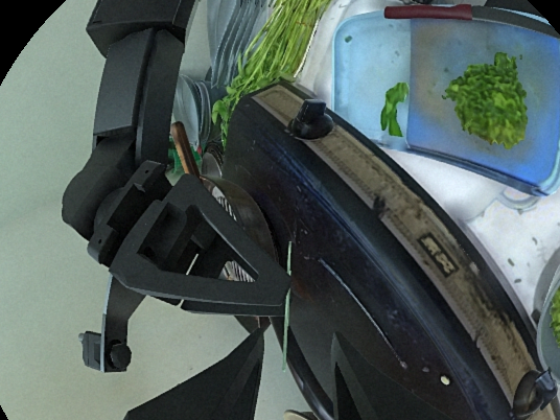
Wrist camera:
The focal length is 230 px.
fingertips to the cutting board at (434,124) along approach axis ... 14.2cm.
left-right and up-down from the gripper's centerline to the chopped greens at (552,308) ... Right 26.2cm and down 2.6cm.
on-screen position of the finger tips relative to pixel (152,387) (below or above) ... Above.
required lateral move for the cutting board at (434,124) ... Right.
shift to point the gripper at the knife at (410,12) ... Right 11.3cm and up 26.0cm.
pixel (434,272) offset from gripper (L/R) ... Right 12.2cm.
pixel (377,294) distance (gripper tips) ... 13.5cm.
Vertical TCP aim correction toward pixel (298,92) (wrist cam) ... Up.
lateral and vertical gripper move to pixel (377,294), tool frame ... Right 7.6cm and down 4.2cm.
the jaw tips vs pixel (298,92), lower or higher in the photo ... Lower.
